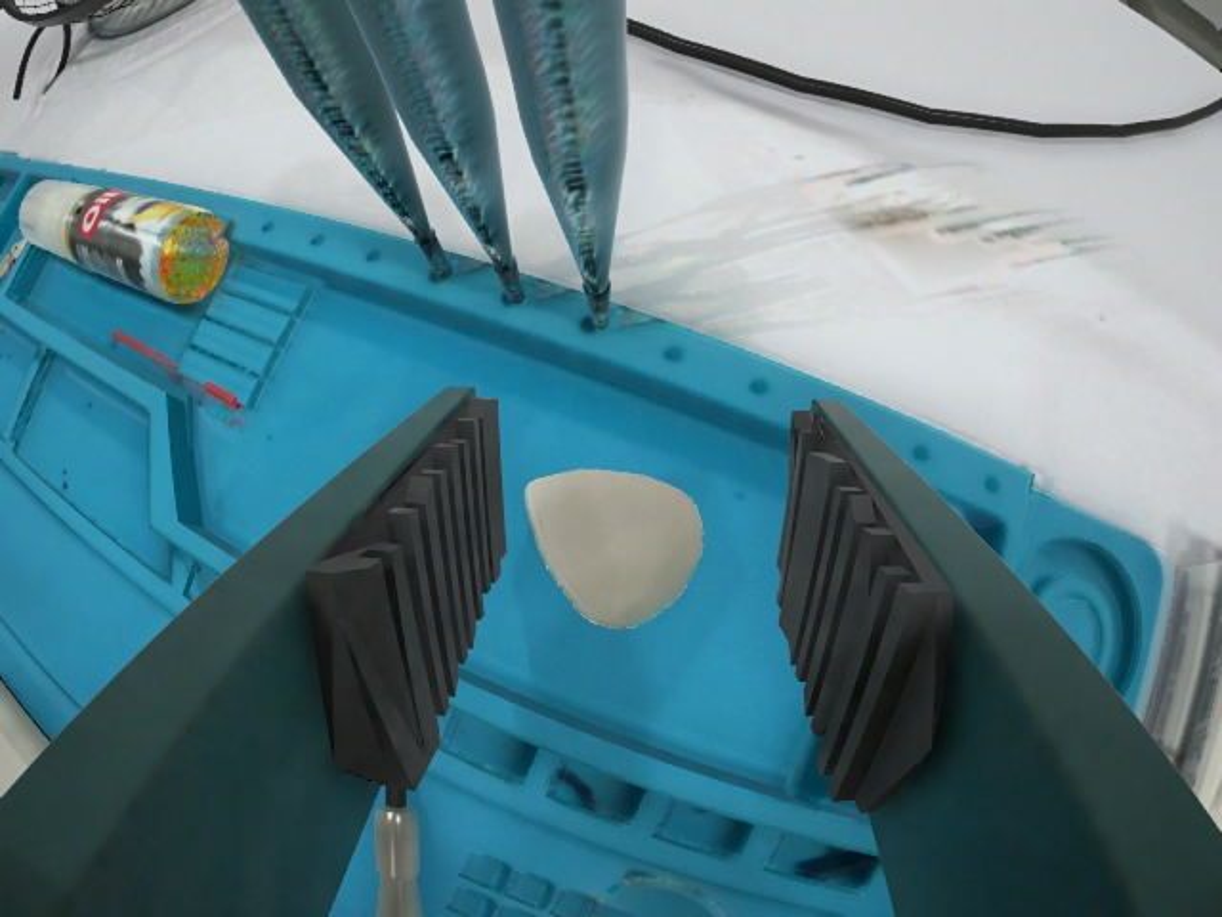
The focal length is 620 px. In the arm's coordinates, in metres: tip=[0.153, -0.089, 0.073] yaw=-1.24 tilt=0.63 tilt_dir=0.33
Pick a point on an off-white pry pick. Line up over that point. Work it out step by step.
Off-white pry pick: at (623, 568)
Spot straight below the gripper: (639, 506)
Offset right in the picture ≈ -0.002 m
Offset up in the picture ≈ -0.011 m
Picture right, in the arm's axes = (cos(yaw), sin(yaw)) = (cos(-1.24), sin(-1.24)) = (0.325, -0.946)
Picture up, in the arm's axes = (-sin(yaw), cos(yaw)) = (0.946, 0.325)
Move = offset right × picture right + offset up × picture up = -0.002 × (0.325, -0.946) + (-0.011) × (0.946, 0.325) = (-0.011, -0.002) m
Target = tip + move = (0.153, -0.089) + (-0.011, -0.002) = (0.142, -0.091) m
Length of the move = √((-0.011)² + (-0.002)²) = 0.011 m
Lined up to begin with (within 0.02 m)? 0.011 < 0.02, so yes
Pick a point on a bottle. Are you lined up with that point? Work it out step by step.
Bottle: at (54, 218)
Spot straight below the gripper: (639, 506)
Offset right in the picture ≈ -0.151 m
Offset up in the picture ≈ 0.060 m
Picture right, in the arm's axes = (cos(yaw), sin(yaw)) = (cos(-1.24), sin(-1.24)) = (0.325, -0.946)
Picture up, in the arm's axes = (-sin(yaw), cos(yaw)) = (0.946, 0.325)
Move = offset right × picture right + offset up × picture up = -0.151 × (0.325, -0.946) + 0.060 × (0.946, 0.325) = (0.008, 0.162) m
Target = tip + move = (0.153, -0.089) + (0.008, 0.162) = (0.161, 0.073) m
Length of the move = √(0.008² + 0.162²) = 0.162 m
Lined up (within 0.02 m)? 0.162 ≥ 0.02, so no
